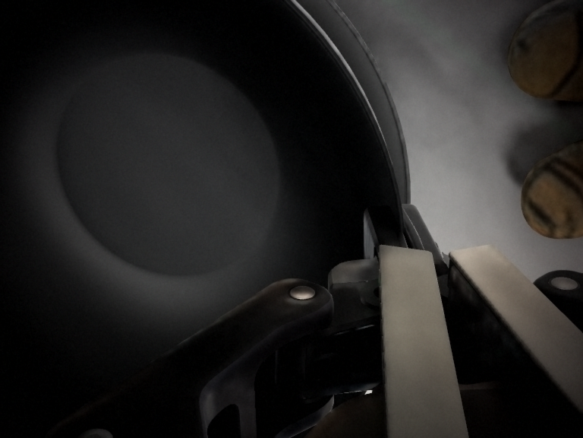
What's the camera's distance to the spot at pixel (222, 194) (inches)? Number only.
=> 9.0
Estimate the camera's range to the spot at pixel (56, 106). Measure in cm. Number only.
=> 22.5
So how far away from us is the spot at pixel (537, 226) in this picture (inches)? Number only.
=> 8.6
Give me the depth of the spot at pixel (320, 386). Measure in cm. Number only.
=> 12.4
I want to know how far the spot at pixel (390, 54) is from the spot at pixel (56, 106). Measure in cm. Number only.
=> 12.3
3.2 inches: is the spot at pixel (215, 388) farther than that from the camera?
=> Yes.
